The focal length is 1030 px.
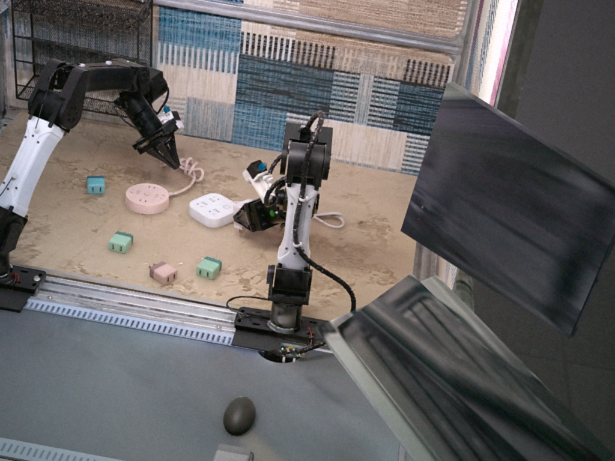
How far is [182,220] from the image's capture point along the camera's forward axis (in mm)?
2403

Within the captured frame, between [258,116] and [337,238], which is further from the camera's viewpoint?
[258,116]

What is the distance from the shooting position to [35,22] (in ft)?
8.821

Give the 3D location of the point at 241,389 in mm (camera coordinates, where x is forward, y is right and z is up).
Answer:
(1928, -124, -297)

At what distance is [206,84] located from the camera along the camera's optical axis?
271.9cm

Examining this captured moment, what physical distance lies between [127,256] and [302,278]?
17.96 inches

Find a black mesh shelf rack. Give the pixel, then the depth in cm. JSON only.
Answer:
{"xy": [143, 14], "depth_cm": 251.8}

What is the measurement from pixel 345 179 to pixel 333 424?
925mm

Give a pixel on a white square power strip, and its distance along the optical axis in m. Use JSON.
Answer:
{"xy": [210, 213], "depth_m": 2.386}

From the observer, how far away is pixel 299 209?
1920 mm

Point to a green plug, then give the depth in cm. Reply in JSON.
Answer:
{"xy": [209, 269], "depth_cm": 220.3}

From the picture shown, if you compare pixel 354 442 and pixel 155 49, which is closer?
pixel 354 442

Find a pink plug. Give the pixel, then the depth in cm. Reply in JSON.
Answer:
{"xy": [162, 271], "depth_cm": 217.6}

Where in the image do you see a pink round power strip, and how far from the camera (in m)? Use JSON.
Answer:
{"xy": [143, 198], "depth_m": 2.406}

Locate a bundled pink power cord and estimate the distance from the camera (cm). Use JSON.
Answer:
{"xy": [191, 171], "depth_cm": 254.7}

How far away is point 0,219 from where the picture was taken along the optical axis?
204.4 cm

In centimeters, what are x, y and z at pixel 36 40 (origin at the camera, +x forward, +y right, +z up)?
(254.6, -66.9, 47.0)

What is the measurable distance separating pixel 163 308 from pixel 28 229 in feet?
1.336

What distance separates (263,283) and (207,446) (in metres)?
0.516

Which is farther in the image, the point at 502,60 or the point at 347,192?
the point at 347,192

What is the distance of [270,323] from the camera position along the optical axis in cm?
206.2

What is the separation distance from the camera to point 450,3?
2505 mm

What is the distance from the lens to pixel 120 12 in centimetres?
246.9
